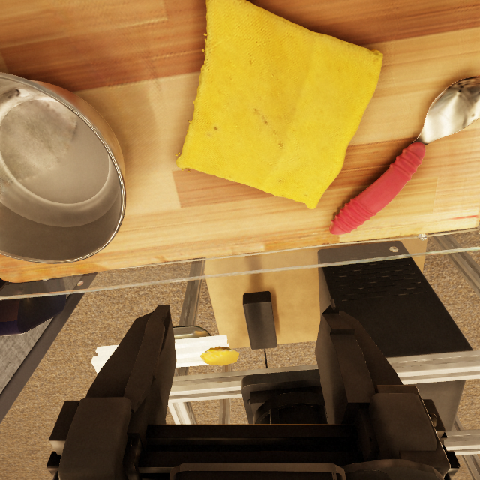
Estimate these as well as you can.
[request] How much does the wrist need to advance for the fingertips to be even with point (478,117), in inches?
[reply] 5.7 inches
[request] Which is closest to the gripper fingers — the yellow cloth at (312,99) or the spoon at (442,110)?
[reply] the yellow cloth
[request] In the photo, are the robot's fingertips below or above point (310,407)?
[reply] above
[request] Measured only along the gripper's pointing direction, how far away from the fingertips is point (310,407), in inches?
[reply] 3.8 inches
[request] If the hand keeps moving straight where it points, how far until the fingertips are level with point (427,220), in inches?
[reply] 5.7 inches
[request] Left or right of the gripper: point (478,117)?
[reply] right
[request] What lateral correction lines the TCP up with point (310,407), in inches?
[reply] right: 2.4 inches
